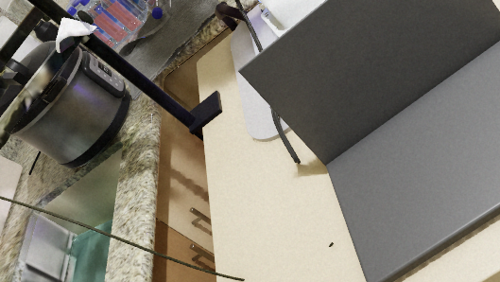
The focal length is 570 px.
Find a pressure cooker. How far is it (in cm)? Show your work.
Location: (106, 107)
Opposite edges: (49, 157), (115, 73)
Size in pixels = √((115 − 49)² + (157 − 73)²) = 107 px
Real size ≈ 25.9 cm
Depth = focal length × real size / size in pixels = 570 × 25.9 / 107 = 138.0 cm
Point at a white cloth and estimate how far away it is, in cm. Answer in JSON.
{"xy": [73, 27], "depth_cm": 96.9}
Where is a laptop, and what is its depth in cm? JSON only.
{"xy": [406, 182], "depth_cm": 73.7}
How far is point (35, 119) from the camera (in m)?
1.298
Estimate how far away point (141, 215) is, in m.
1.128
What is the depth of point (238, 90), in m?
1.191
